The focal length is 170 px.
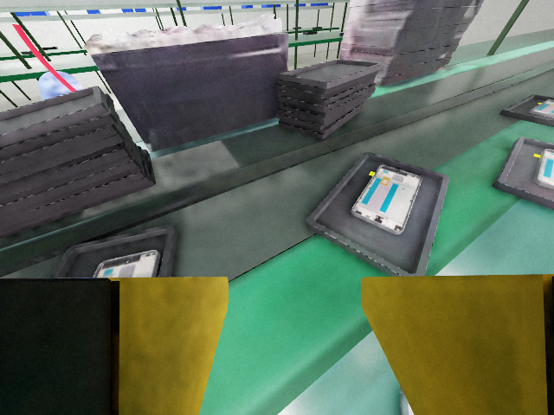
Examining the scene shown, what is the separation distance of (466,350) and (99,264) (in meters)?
0.360

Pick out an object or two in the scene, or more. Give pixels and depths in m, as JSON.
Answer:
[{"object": "dark tray", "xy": [334, 220], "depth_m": 0.279}]

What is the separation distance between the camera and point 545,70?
852 mm

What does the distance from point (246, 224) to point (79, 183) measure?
11.45 inches

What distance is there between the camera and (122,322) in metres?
0.024

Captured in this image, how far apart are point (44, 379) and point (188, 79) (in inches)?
21.36

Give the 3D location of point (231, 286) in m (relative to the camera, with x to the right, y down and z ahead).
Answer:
(-0.058, 0.101, 0.220)

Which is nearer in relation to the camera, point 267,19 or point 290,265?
point 290,265

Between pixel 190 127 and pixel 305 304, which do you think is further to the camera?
pixel 190 127

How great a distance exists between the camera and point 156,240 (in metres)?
0.266

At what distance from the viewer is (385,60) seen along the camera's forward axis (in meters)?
0.737

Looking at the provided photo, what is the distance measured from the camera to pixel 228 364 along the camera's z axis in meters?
0.170

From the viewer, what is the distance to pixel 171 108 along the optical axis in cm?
42.9

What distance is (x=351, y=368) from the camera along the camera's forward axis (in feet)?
0.539

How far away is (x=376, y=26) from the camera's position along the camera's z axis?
2.393ft

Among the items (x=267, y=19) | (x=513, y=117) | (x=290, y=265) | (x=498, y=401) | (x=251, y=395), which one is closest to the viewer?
(x=498, y=401)

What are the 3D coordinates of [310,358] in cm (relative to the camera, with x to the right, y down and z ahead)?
(3.3, 14.9, 17.0)

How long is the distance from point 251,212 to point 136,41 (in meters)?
0.415
